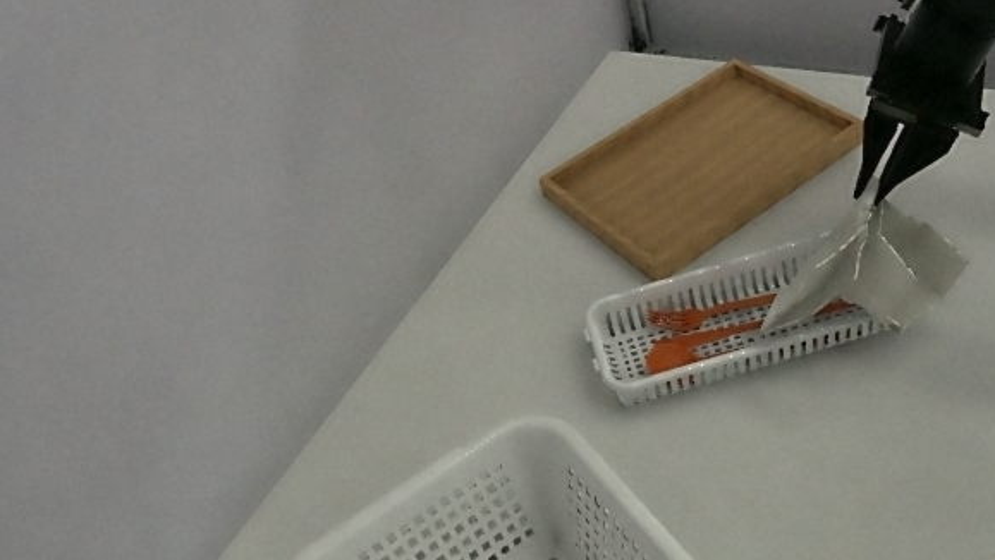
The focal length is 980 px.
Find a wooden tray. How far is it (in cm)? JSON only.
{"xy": [715, 231], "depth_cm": 92.5}
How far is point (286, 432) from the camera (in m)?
0.827
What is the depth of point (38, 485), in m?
0.632
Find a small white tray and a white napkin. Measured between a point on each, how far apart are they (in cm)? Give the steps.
Small white tray: at (799, 246), depth ≈ 85.9 cm
White napkin: at (865, 267), depth ≈ 73.2 cm
Gap across the image ≈ 1.7 cm
Depth gap = 85.9 - 73.2 = 12.7 cm
Total distance = sqrt(gap across the image^2 + depth gap^2) = sqrt(1.7^2 + 12.7^2) = 12.8 cm
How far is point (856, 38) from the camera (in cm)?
115.5
